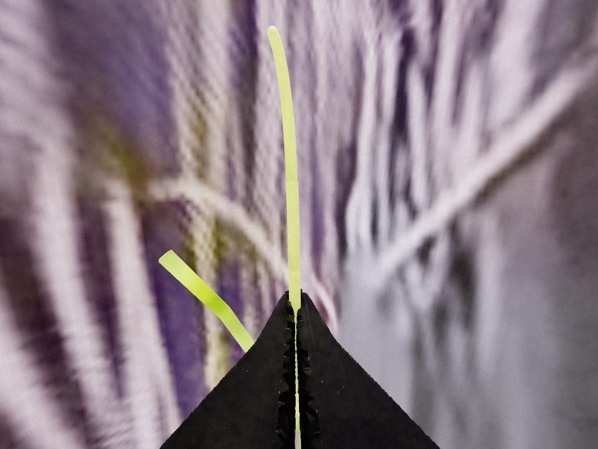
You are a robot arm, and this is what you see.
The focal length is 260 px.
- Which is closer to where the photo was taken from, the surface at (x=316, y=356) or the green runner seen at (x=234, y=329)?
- the surface at (x=316, y=356)
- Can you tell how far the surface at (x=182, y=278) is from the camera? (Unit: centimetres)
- 11.5 cm
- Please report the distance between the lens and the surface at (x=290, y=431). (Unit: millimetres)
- 49 mm
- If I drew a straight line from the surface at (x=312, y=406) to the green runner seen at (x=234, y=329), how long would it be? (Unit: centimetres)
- 9.8 cm
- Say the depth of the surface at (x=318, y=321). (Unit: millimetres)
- 71 mm
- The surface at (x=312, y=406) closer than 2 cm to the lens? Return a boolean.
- false
